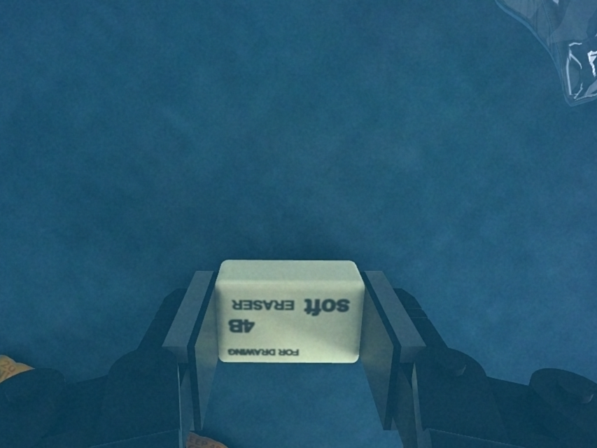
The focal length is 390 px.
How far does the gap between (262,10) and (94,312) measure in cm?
11.4

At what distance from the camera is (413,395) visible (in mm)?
72

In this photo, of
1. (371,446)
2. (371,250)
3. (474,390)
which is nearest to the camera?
(474,390)

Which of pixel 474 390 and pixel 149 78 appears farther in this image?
pixel 149 78

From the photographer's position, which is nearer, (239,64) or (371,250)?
(239,64)

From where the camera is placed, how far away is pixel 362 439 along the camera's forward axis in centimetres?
15.8

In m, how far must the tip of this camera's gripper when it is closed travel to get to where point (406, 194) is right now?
0.053

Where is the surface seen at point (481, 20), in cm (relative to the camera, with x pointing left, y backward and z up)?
(-5.1, -11.3, 5.7)

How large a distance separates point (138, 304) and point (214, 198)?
4.8 centimetres

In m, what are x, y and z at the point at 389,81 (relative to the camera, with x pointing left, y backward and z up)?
(-0.027, -0.116, 0.042)

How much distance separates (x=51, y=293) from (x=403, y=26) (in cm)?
14.2

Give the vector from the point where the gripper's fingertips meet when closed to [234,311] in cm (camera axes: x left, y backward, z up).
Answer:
(1.4, 0.8, 0.1)

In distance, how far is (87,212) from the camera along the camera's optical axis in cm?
12.4

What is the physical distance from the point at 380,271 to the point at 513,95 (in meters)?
0.066

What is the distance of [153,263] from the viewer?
0.130 meters

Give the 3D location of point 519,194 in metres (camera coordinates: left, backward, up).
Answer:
(-0.070, -0.129, 0.010)

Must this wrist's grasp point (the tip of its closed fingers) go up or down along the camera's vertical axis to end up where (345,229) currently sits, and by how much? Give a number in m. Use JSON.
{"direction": "up", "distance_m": 0.022}

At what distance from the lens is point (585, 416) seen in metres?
0.063

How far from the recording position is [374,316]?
9.5 cm

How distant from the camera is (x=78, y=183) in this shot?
12.1cm

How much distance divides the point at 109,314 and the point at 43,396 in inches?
3.07

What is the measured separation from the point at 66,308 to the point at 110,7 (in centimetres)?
9.9

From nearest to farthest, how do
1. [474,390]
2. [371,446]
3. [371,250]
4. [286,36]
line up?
[474,390], [286,36], [371,250], [371,446]

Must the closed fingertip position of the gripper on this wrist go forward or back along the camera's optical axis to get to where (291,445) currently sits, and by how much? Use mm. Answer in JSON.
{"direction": "forward", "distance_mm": 46}

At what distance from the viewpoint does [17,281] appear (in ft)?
0.426

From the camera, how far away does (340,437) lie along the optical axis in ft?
0.516

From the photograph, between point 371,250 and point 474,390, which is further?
point 371,250
